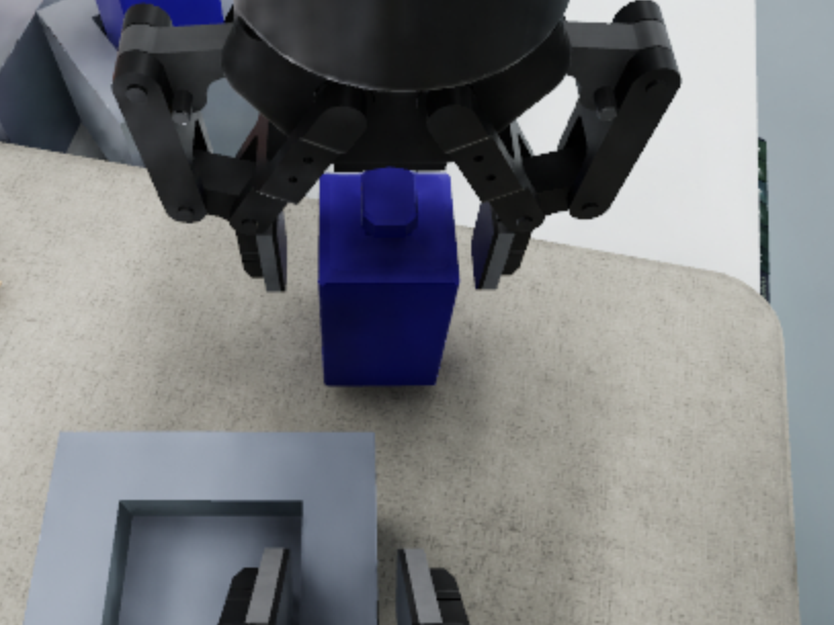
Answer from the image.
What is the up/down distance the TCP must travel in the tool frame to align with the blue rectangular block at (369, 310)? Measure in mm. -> Around 61 millimeters up, I think.
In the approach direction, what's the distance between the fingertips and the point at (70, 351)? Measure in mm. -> About 126 millimeters, forward only.
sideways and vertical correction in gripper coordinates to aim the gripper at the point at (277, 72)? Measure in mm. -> The gripper should go 16 millimeters left and 129 millimeters up.
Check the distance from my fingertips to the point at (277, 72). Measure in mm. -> My estimate: 130 millimeters.
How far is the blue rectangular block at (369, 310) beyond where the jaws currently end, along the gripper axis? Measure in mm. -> Roughly 70 millimeters ahead of the tips.
